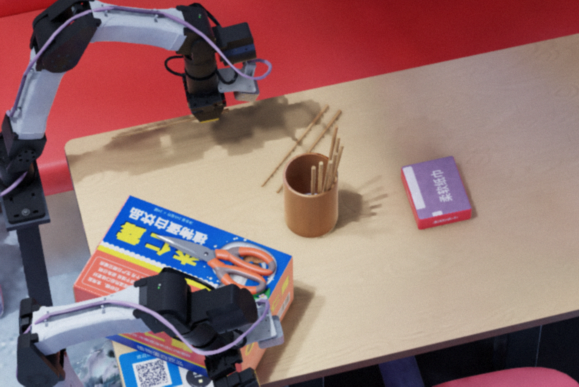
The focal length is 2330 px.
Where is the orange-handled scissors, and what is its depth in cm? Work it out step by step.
Location: (192, 249)
Opposite edges: (157, 237), (266, 275)
Span in pixels = sqrt((266 - 157)**2 + (275 - 237)**2) = 115 px
Physical span ~ 20.8 cm
Distance from the camera = focal length * physical span / span in pixels = 2330 * 20.8 / 115 = 421.4 cm
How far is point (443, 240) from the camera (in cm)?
427.9
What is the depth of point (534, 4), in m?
5.017
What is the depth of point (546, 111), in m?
4.470
